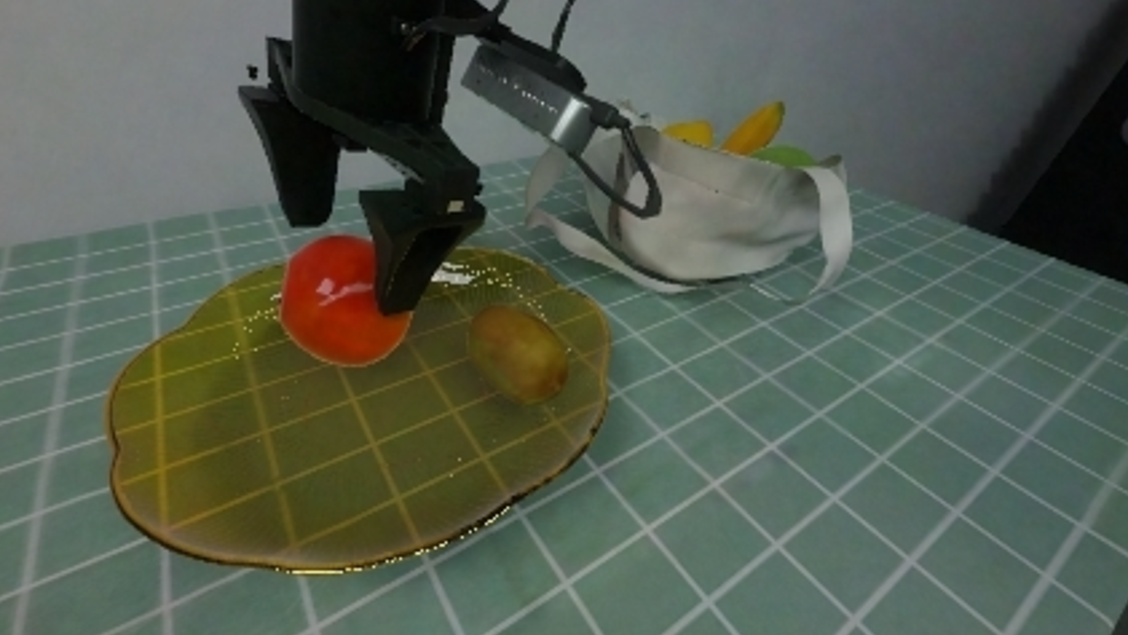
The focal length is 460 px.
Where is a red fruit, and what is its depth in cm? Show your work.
Pixel: (341, 277)
Edges: (305, 244), (372, 364)
Apparent size = √((372 − 305)² + (364 − 244)²) = 137 px
Physical size ≈ 7.3 cm
Depth = focal length × physical size / apparent size = 460 × 7.3 / 137 = 24.5 cm
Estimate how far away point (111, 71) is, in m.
0.358
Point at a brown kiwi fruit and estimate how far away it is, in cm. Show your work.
Pixel: (513, 341)
Edges: (477, 312), (558, 393)
Apparent size = √((558 − 477)² + (393 − 312)²) = 115 px
Physical size ≈ 6.4 cm
Depth = focal length × physical size / apparent size = 460 × 6.4 / 115 = 25.6 cm
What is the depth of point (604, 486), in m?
0.237
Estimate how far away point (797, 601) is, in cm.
19.9
